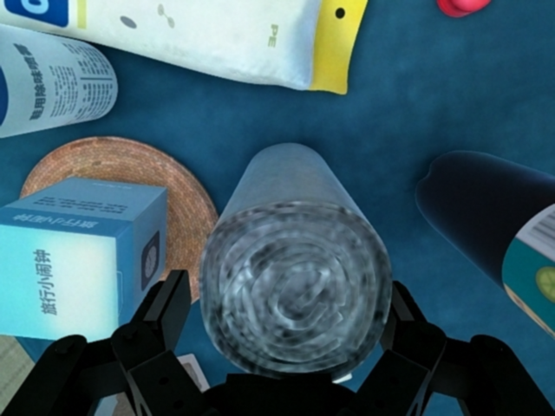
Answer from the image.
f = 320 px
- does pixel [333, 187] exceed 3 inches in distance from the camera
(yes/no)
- Yes.
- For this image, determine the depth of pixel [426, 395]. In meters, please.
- 0.110 meters.
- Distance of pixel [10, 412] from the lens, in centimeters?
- 8.4 centimeters.
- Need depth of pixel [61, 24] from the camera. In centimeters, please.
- 17.2 centimeters.
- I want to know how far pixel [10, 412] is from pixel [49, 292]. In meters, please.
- 0.101 meters.
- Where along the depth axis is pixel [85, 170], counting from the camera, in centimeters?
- 23.3 centimeters.
